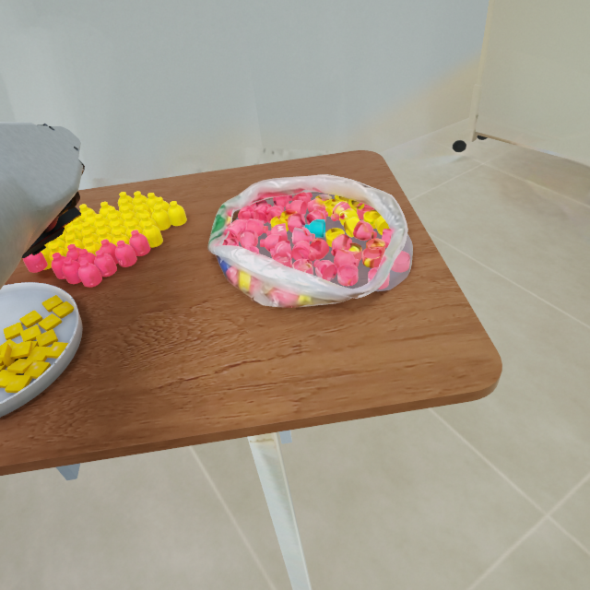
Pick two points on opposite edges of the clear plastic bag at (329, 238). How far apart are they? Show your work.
Actual span ≈ 28.7 cm
Opposite edges: (208, 249), (407, 232)
Apparent span = √((407 - 208)² + (249 - 232)²) = 200 px
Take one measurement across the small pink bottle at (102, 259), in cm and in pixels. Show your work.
Actual span ≈ 4.1 cm
Opposite edges: (97, 250), (111, 274)
Apparent span = √((111 - 97)² + (274 - 250)²) = 28 px
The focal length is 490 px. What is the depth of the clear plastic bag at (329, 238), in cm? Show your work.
Depth = focal length · actual span / apparent span = 490 · 28.7 / 200 = 70.3 cm
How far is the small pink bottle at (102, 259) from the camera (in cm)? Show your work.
Depth = focal length · actual span / apparent span = 490 · 4.1 / 28 = 71.7 cm
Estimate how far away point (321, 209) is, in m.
0.79
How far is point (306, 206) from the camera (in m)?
0.81
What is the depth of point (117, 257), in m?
0.74
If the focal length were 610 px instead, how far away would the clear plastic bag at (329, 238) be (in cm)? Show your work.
Depth = focal length · actual span / apparent span = 610 · 28.7 / 200 = 87.5 cm
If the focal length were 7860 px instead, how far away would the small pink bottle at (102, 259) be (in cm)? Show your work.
Depth = focal length · actual span / apparent span = 7860 · 4.1 / 28 = 1150.9 cm
